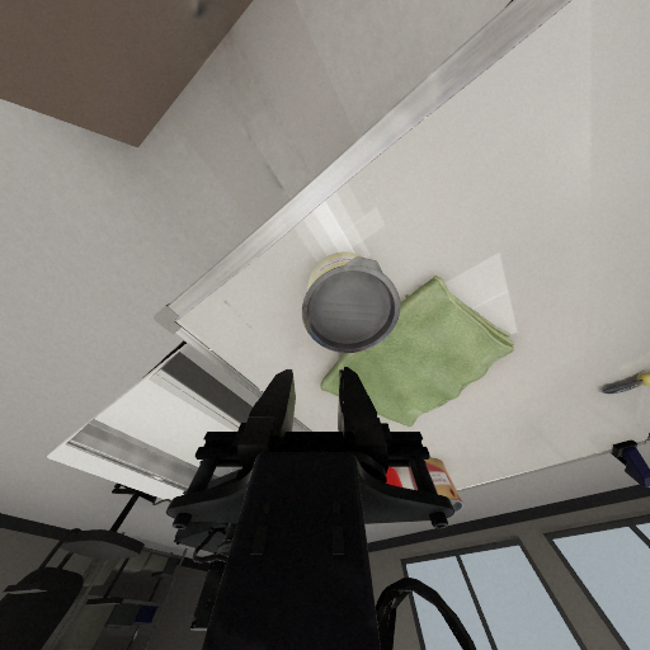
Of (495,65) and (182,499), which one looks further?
(495,65)

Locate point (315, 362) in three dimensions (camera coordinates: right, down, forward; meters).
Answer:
(-0.011, 0.044, 0.226)

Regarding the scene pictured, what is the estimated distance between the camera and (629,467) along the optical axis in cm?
32.7

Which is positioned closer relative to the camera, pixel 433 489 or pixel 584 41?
pixel 433 489

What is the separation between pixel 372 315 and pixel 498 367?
0.207m

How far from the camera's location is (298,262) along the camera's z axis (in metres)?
0.169

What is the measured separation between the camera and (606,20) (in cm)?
10.7

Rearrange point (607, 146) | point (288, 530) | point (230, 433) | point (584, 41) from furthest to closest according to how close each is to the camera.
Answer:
point (607, 146) → point (584, 41) → point (230, 433) → point (288, 530)

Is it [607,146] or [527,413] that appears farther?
[527,413]

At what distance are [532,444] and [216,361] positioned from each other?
0.507 m

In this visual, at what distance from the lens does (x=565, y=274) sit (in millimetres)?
178

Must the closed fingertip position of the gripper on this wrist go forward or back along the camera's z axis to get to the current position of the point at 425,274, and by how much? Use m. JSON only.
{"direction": "forward", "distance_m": 0.050}

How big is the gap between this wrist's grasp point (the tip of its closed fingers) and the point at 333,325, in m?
0.042

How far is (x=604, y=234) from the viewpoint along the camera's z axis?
162mm

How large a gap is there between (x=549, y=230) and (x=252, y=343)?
0.287m

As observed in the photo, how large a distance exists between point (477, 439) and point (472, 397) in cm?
11.1

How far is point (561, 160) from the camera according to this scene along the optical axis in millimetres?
137

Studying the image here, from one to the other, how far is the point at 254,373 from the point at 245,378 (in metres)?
0.014

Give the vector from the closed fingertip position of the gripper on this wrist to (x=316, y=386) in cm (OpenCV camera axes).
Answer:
(-0.5, 4.2, 12.0)

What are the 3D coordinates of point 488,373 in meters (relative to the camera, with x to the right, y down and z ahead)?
(0.202, 0.061, 0.240)

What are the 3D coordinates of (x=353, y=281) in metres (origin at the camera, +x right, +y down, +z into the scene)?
(0.019, -0.029, 0.129)

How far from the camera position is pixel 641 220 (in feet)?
0.514

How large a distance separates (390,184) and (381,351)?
0.461 feet

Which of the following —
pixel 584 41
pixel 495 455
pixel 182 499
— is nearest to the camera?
pixel 182 499

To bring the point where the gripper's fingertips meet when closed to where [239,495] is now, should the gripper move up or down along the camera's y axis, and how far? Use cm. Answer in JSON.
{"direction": "down", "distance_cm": 1.8}

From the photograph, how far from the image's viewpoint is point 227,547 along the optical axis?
247mm

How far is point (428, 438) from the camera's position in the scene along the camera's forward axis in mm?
309
